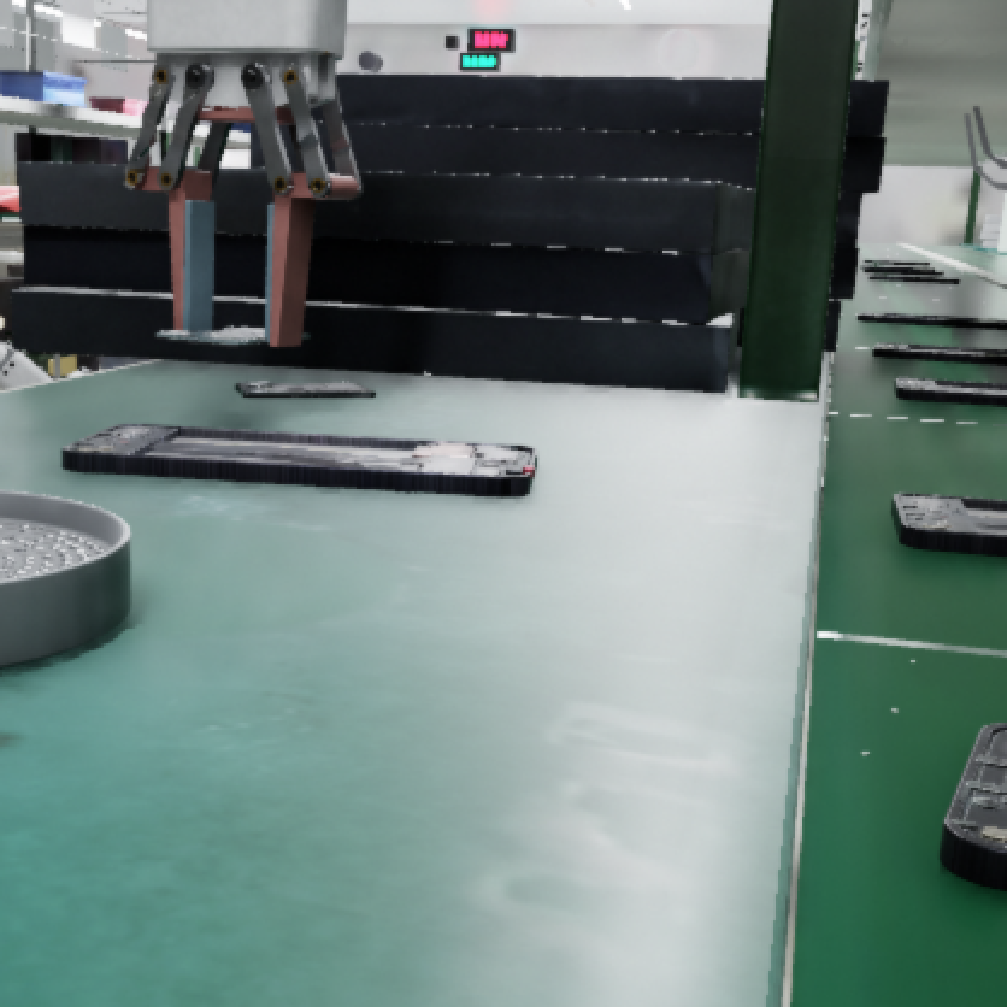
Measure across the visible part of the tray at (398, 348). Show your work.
Physical size ≈ 3.9 cm
Edge pixels: (372, 373), (374, 306)
Apparent size = √((374 − 372)² + (373 − 306)²) = 67 px
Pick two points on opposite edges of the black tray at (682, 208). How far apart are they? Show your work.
Physical size ≈ 3.8 cm
Edge pixels: (533, 245), (535, 176)
Apparent size = √((535 − 533)² + (245 − 176)²) = 69 px
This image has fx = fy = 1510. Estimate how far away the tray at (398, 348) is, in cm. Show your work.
Distance from the camera = focal length × physical size / apparent size = 1510 × 3.9 / 67 = 87.9 cm
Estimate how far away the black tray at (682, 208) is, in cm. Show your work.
Distance from the camera = focal length × physical size / apparent size = 1510 × 3.8 / 69 = 83.2 cm
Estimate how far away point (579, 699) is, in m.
0.31
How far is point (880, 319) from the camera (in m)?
1.70
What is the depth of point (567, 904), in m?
0.22
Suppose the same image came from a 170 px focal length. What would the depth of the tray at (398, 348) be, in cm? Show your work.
Distance from the camera = focal length × physical size / apparent size = 170 × 3.9 / 67 = 9.9 cm
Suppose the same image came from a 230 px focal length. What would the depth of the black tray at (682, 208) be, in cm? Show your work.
Distance from the camera = focal length × physical size / apparent size = 230 × 3.8 / 69 = 12.7 cm
